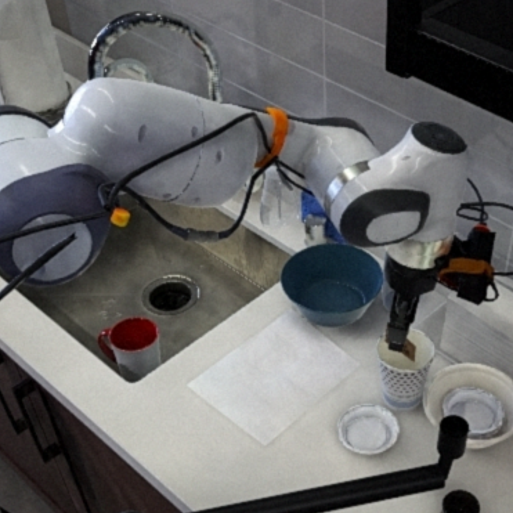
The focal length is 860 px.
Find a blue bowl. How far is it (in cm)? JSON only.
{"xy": [335, 300], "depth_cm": 151.3}
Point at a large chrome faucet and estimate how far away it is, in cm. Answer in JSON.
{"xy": [122, 22], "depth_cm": 145.7}
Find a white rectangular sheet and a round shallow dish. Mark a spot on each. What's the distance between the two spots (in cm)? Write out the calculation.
White rectangular sheet: pixel (306, 374), depth ≈ 139.5 cm
Round shallow dish: pixel (466, 403), depth ≈ 133.3 cm
Difference across the image ≈ 25.5 cm
Depth difference = 139.5 - 133.3 = 6.2 cm
Straight-line distance = sqrt(difference across the image^2 + depth difference^2) = sqrt(25.5^2 + 6.2^2) = 26.2 cm
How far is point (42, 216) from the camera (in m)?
0.726
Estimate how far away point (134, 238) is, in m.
1.898
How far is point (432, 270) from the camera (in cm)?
111.7
